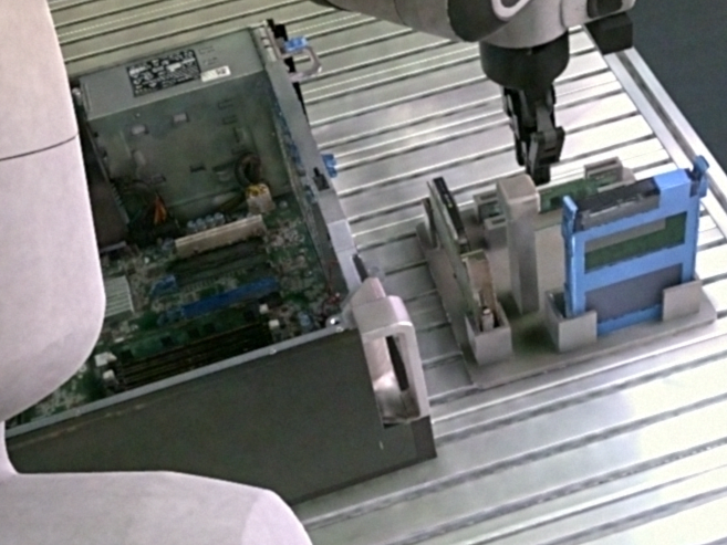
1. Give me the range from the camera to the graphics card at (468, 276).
about 92.3 centimetres
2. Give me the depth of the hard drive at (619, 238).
about 88.3 centimetres
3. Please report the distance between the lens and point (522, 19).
about 86.6 centimetres
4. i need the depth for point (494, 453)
about 91.1 centimetres
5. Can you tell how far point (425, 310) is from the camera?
about 102.7 centimetres
